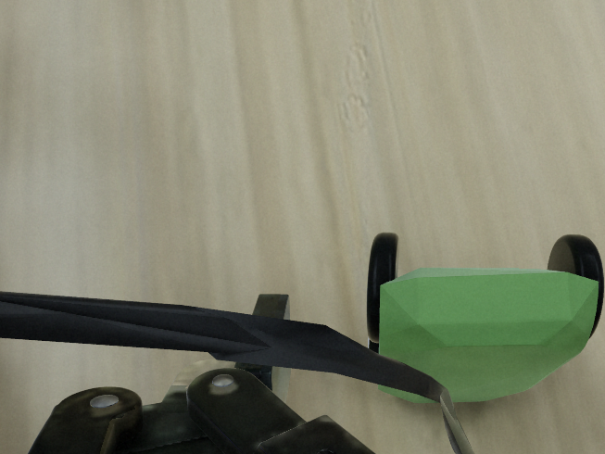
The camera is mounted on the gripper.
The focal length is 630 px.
Question: As seen in the photo, which lies farther from the camera: pixel (189, 17) or the green toy car at (523, 344)?
Answer: pixel (189, 17)

Question: Is pixel (300, 268) or pixel (250, 36) the nearer one?
Answer: pixel (300, 268)

Question: Report the point-to-point distance between pixel (300, 268) and pixel (599, 123). (in millimeters)
Answer: 144

Question: What's the camera's distance to pixel (88, 150), in millimeters?
Answer: 279

Question: Is pixel (599, 123) less than 100 mm out from the lens?
Answer: no

